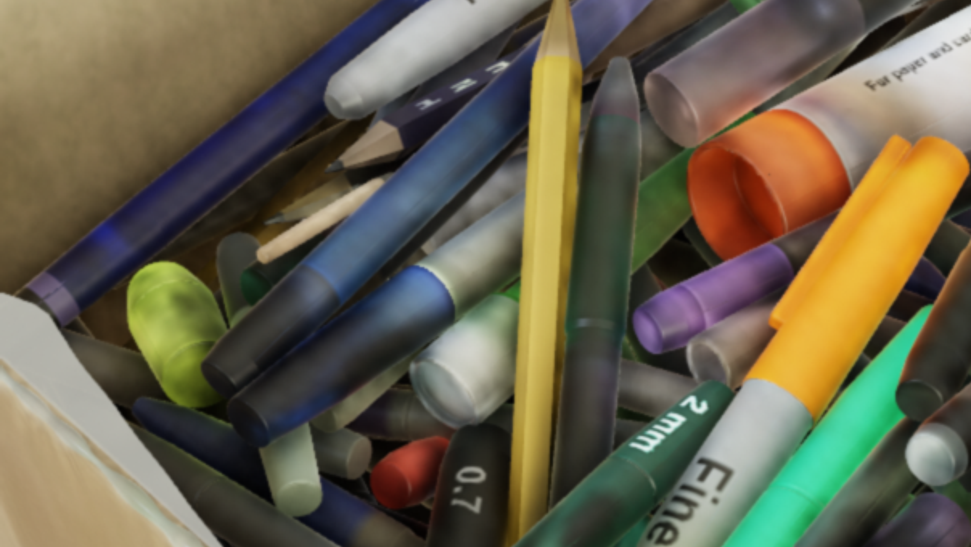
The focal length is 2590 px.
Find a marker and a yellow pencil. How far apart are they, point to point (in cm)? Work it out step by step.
Marker: pixel (335, 354), depth ≈ 38.3 cm
Yellow pencil: pixel (534, 317), depth ≈ 39.3 cm
Offset across the image ≈ 2.9 cm
Depth offset = 39.3 − 38.3 = 1.0 cm
Total distance = √(offset across the image² + depth offset²) = √(2.9² + 1.0²) = 3.1 cm
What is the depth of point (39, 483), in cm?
33.6
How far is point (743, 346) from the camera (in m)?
0.391
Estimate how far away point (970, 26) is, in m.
0.441
